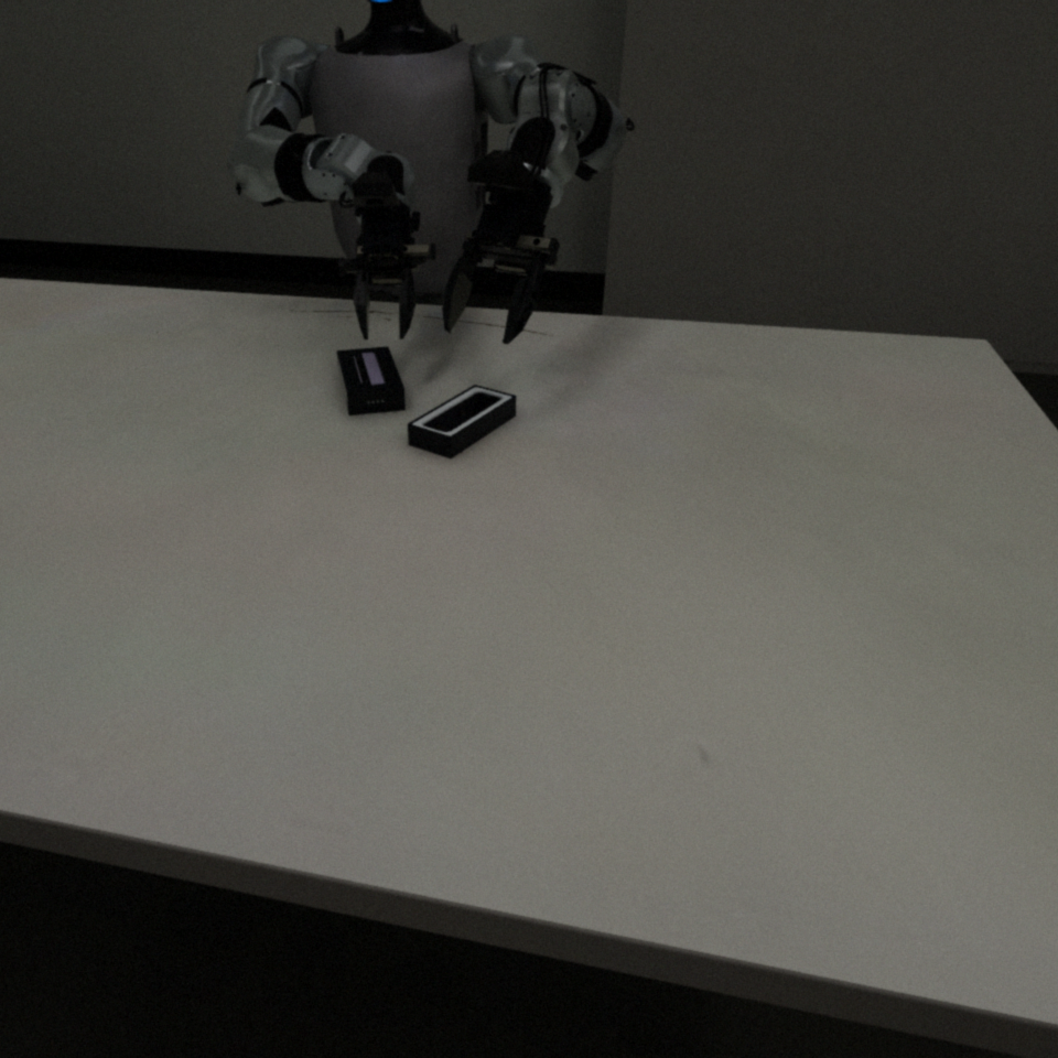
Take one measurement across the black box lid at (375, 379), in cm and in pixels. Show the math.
True size ≈ 5.5 cm
Opposite edges: (341, 383), (399, 377)
Apparent size = sqrt((399 - 341)^2 + (383 - 377)^2) = 58 px
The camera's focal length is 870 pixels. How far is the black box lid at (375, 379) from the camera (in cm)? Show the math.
Depth = focal length * true size / apparent size = 870 * 5.5 / 58 = 82.5 cm
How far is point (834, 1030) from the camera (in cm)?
109.6
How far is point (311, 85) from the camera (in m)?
1.058
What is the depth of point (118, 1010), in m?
1.129
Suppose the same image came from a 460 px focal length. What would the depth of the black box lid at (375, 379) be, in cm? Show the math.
Depth = focal length * true size / apparent size = 460 * 5.5 / 58 = 43.6 cm
